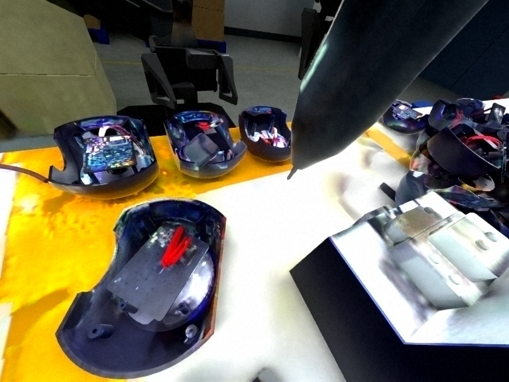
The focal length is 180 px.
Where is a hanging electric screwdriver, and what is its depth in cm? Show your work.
Location: (340, 109)
Edge pixels: (326, 33), (397, 98)
Size in the image = √((397 − 326)² + (98 − 33)²) = 96 px
Physical size ≈ 3.2 cm
Distance from the camera = focal length × physical size / size in the image = 180 × 3.2 / 96 = 6.0 cm
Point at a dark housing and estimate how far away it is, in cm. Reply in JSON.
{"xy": [265, 128], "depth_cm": 29.6}
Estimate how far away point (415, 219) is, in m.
0.109
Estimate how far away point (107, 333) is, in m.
0.101
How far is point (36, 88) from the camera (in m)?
0.932
